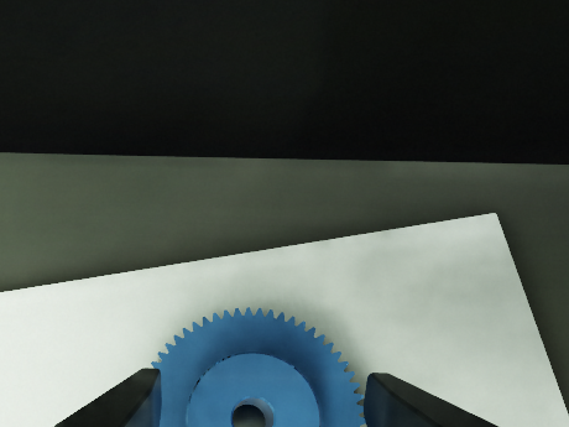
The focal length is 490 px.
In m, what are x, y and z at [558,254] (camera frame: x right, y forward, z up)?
(0.086, 0.174, -0.016)

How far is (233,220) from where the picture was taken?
164mm

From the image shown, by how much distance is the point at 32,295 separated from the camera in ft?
0.449

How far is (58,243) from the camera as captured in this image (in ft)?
0.499

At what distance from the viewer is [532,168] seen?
18.8 centimetres

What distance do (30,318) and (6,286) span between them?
0.018m

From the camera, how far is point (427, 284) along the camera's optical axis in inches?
6.16

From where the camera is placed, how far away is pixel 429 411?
8.4cm

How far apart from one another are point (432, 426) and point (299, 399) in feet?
0.142

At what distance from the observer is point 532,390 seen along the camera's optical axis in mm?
146

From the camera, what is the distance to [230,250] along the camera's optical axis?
6.27 inches

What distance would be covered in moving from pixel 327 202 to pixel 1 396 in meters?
0.120

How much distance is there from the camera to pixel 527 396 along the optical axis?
0.145m

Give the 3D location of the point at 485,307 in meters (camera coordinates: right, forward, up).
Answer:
(0.059, 0.155, -0.030)

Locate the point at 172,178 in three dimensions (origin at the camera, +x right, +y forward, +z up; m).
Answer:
(-0.039, 0.168, 0.010)
